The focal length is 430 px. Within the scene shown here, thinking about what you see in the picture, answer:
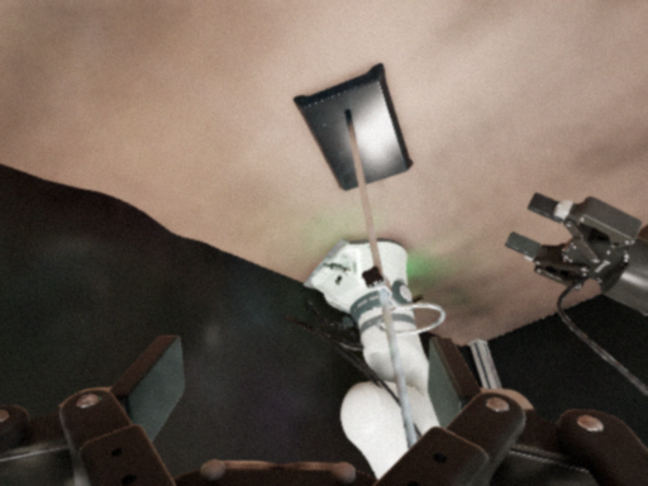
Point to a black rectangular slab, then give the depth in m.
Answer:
(351, 130), 0.600 m

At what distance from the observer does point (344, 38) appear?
56.6 cm

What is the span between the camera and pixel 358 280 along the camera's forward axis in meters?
0.854

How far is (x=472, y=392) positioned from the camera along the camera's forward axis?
112 mm

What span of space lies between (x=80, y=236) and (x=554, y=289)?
3.717 ft

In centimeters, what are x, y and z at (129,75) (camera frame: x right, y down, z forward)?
(-26.0, -22.5, 57.7)

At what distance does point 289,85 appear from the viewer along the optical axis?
61.3 cm

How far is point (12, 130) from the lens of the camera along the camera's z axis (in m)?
0.633

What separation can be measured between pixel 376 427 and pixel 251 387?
0.257 metres

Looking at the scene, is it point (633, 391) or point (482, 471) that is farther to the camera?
point (633, 391)

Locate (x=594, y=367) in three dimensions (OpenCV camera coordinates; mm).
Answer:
(745, 344, 1187)

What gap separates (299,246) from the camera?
91.7 cm

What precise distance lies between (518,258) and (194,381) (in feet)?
2.541

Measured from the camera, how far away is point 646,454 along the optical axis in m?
0.085

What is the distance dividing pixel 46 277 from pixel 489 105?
0.716 meters

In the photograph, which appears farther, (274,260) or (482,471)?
(274,260)

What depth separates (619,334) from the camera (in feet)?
3.841

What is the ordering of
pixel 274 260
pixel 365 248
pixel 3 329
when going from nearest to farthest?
pixel 3 329
pixel 365 248
pixel 274 260
